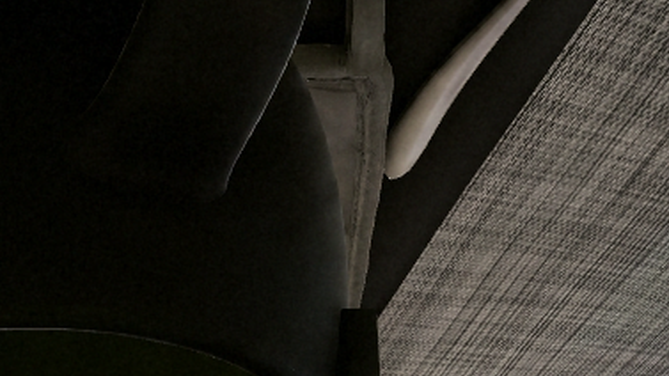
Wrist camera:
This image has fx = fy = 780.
### How far off is the silver fork seen at x=398, y=146 from the spot at pixel x=535, y=190? Round it.
0.07 metres

### What's the z-distance of the silver fork seen at x=398, y=146 from the camera? Round it.
0.26 metres

### What's the depth to the spot at pixel x=527, y=20? Round it.
0.24 metres

### Compared with the spot at pixel x=535, y=190, is the spot at pixel x=201, y=325 farther from the camera?
No

### Can you tell if the spot at pixel x=639, y=82 is closer to the camera than the spot at pixel x=151, y=55?
No

### Find the distance between the spot at pixel x=238, y=311 and the camera. Round it.
0.10 metres

### How far is the spot at pixel x=267, y=249 from where the picture was taken? Round it.
0.10 metres

### The spot at pixel x=639, y=82 from the spot at pixel x=238, y=311, distance? Round it.
0.21 metres

